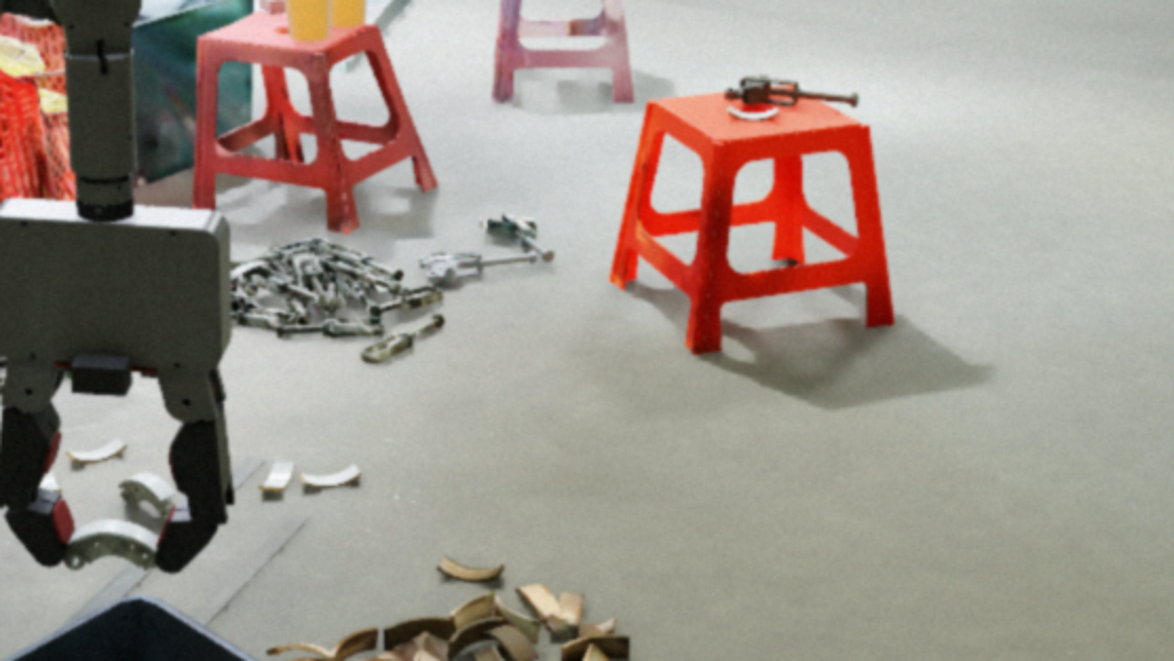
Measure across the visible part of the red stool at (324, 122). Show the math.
True size: about 31.9 cm
Opposite edges: (196, 118), (413, 126)
Apparent size = sqrt((413 - 196)^2 + (126 - 118)^2) = 217 px
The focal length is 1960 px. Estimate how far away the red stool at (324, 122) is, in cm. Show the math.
Depth = focal length * true size / apparent size = 1960 * 31.9 / 217 = 288.1 cm
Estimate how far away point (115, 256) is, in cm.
143.9
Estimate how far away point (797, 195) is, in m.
2.623
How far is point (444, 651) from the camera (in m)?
1.748
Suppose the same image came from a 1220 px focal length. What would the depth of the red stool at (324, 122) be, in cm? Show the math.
Depth = focal length * true size / apparent size = 1220 * 31.9 / 217 = 179.3 cm
